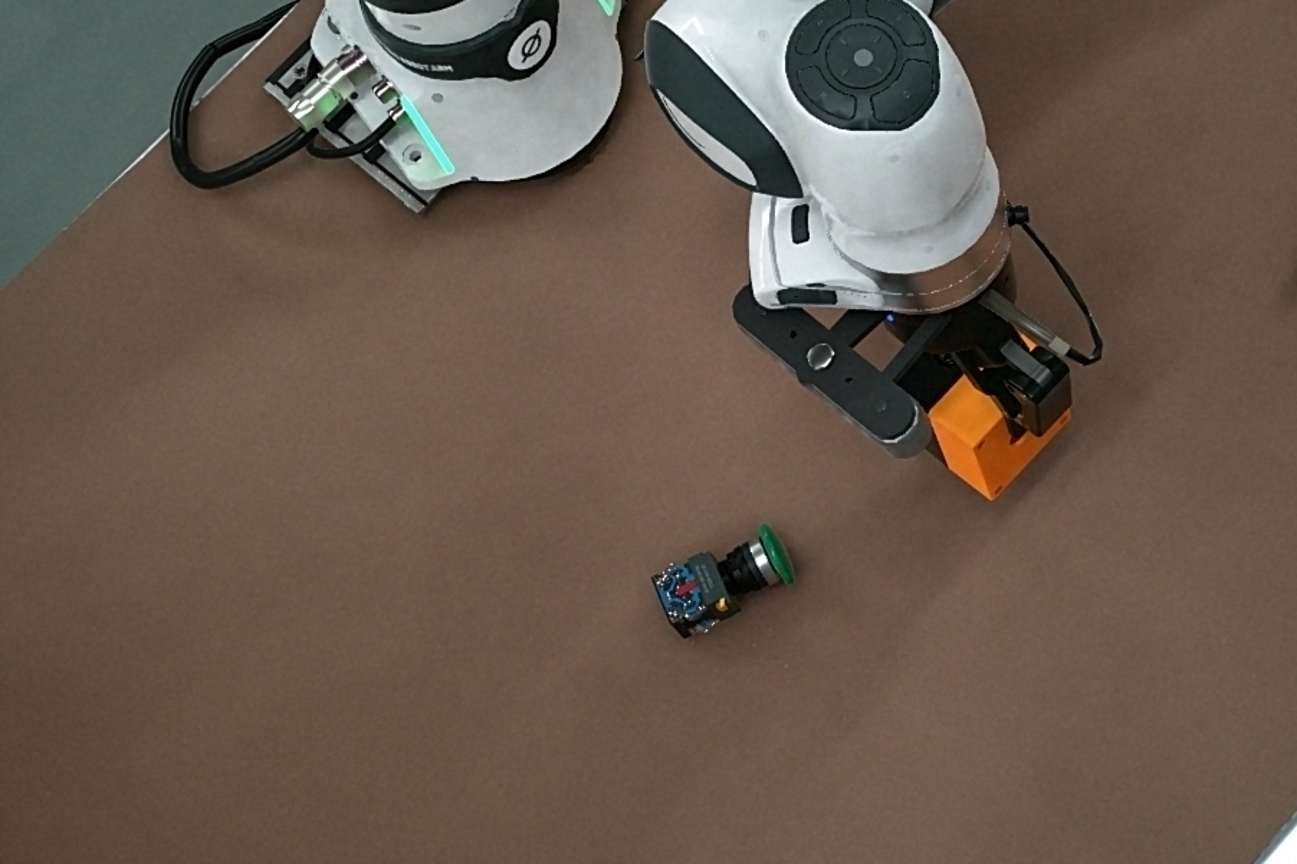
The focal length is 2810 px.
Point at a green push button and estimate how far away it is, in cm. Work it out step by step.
Location: (693, 593)
Edge pixels: (662, 608), (787, 554)
Span in the image = √((787 - 662)² + (608 - 554)²) = 136 px
True span ≈ 8.0 cm
Depth = focal length · true span / span in the image = 2810 · 8.0 / 136 = 165.3 cm
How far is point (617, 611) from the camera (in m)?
1.690
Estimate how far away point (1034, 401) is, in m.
1.450
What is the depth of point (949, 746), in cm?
160.5
